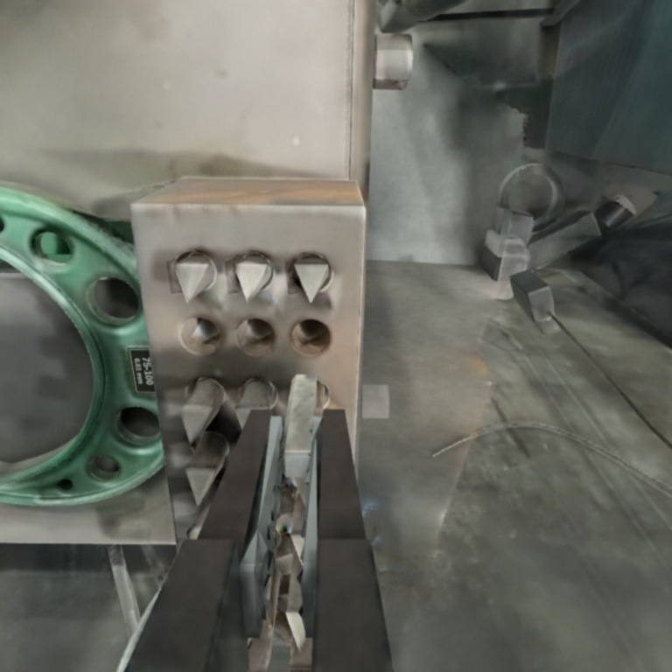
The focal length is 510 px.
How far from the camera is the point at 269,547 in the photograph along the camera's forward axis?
8.7cm

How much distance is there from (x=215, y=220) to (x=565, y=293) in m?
1.083

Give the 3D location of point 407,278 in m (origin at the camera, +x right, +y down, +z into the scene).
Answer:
(0.156, -0.125, 1.125)

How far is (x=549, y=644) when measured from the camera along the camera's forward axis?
0.365 meters

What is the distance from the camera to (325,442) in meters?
0.096

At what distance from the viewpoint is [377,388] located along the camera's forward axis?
25.4 cm

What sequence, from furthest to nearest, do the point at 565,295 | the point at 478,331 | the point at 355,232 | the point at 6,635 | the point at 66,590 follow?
the point at 565,295, the point at 478,331, the point at 66,590, the point at 6,635, the point at 355,232

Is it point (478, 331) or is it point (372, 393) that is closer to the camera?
point (372, 393)

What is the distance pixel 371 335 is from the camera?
2.745 feet

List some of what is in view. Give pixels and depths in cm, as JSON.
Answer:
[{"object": "green micrometer", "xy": [85, 235], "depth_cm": 19.1}]

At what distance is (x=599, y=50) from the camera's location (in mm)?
894

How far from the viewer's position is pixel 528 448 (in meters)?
0.577

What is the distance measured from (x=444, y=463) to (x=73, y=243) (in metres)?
0.445

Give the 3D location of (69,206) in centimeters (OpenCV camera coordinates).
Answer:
(-9.8, -4.7, 18.9)

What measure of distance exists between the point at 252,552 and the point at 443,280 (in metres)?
1.093

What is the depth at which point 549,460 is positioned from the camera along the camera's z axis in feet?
1.835

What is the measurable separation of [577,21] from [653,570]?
3.199ft

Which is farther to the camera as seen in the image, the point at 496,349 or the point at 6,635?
the point at 496,349
